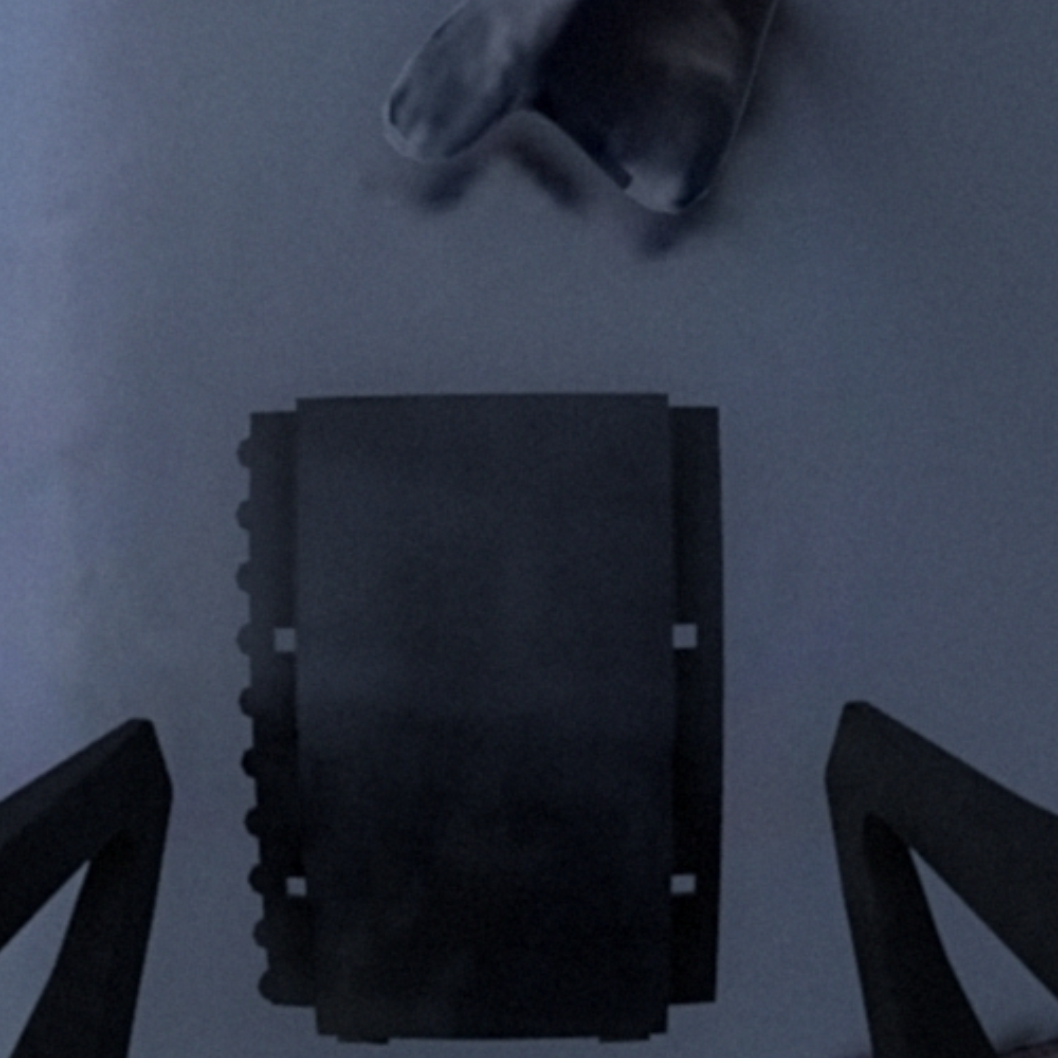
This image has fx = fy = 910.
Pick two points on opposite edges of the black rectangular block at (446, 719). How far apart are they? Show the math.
True size ~ 6.8 cm
Edges: (251, 719), (723, 719)
Size in pixels = 723 - 251 = 472 px
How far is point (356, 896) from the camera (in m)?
0.116
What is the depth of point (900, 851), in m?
0.101
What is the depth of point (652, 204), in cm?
12.6
